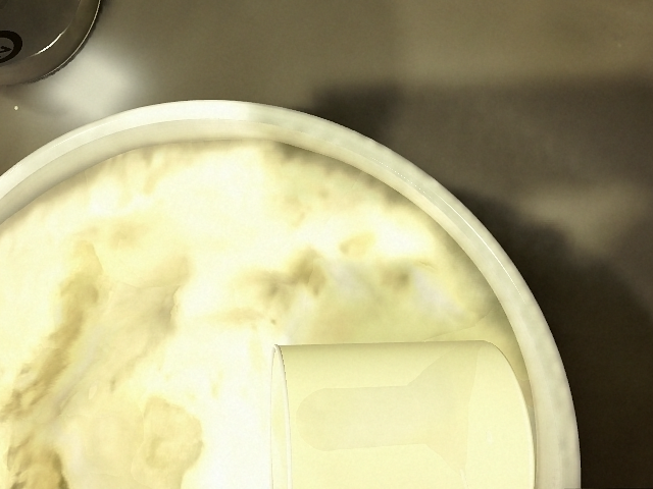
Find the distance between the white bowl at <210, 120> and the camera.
Approximately 153 millimetres
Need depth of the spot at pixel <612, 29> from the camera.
Approximately 200 millimetres
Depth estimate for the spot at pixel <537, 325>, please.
Approximately 140 millimetres
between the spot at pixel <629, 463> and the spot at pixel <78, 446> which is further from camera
The spot at pixel <629, 463>
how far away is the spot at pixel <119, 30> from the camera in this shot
Approximately 227 millimetres
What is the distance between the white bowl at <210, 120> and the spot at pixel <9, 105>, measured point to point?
Approximately 119 millimetres
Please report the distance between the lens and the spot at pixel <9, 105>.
Approximately 235 millimetres
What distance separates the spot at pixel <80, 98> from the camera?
Approximately 231 millimetres
